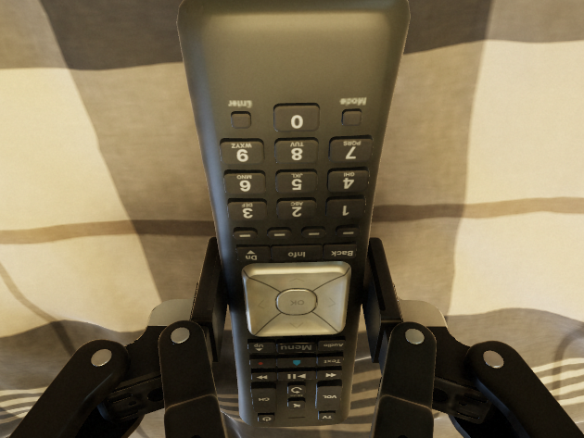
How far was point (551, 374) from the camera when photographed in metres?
0.285

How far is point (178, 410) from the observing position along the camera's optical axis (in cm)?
9.3

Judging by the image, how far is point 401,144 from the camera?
0.582ft

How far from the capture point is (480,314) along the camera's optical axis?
244 mm

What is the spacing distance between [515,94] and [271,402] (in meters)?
0.157

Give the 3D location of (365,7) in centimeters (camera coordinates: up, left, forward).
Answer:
(4.2, -1.5, 8.4)

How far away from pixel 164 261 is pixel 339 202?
0.125 m

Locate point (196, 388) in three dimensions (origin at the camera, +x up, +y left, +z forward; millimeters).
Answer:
(-40, 22, 101)

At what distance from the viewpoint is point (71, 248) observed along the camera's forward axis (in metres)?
0.203

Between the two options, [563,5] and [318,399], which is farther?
[318,399]

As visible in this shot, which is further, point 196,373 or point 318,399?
point 318,399

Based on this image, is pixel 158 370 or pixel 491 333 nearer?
pixel 158 370

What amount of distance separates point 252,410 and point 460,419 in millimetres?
99

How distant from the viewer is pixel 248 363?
0.543ft

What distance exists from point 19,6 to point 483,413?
0.626ft

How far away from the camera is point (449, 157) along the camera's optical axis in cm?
18.2

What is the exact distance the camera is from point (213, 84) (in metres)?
0.093

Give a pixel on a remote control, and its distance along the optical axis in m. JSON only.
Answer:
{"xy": [286, 173], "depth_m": 0.107}
